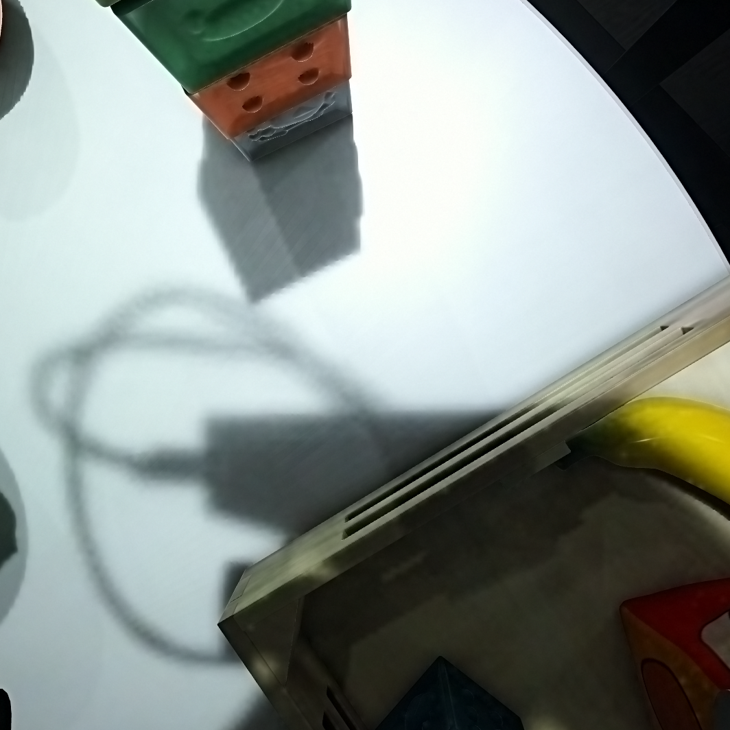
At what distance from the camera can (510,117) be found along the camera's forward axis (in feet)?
0.91

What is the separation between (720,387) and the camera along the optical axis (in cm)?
28.1

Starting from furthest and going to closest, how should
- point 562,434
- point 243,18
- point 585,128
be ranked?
point 585,128, point 562,434, point 243,18

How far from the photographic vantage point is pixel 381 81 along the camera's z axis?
27.5cm

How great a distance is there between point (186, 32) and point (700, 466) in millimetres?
250

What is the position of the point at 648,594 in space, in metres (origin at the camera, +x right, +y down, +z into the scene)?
(0.140, 0.114, 0.292)

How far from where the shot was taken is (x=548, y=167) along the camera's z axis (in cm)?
27.8

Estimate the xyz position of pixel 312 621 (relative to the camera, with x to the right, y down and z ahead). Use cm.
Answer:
(-2.7, 13.1, 29.6)

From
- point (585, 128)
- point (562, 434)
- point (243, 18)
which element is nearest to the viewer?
point (243, 18)

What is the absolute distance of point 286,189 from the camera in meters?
0.28

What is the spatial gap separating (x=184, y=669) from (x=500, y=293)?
0.25m

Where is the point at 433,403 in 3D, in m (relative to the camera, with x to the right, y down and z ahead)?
(0.034, 0.019, 0.290)

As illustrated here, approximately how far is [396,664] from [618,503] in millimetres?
137

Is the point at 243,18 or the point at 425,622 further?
the point at 425,622

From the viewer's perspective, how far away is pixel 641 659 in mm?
277

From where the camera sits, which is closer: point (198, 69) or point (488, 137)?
point (198, 69)

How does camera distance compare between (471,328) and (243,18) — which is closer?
(243,18)

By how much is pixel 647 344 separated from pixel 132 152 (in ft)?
0.83

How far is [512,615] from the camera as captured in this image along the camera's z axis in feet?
0.96

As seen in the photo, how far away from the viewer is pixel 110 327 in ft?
0.95

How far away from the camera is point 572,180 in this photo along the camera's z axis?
0.28 metres

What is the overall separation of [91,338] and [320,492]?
0.454 ft

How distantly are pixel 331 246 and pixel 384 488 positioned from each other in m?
0.12
